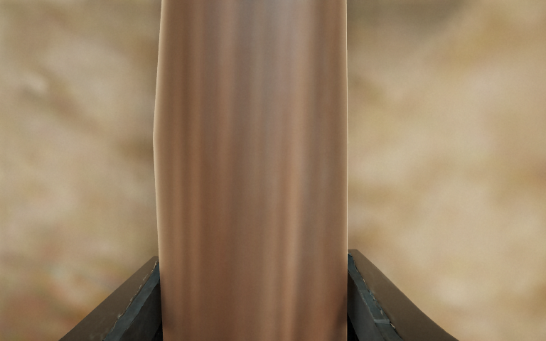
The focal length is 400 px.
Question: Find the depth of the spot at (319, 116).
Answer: The camera is 7cm from the spot at (319, 116).

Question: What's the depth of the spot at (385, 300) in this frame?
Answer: Depth: 7cm.

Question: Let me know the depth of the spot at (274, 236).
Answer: Approximately 7cm.

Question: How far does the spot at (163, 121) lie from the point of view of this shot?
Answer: About 7cm from the camera.

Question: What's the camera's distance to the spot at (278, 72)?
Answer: It's 6cm away.

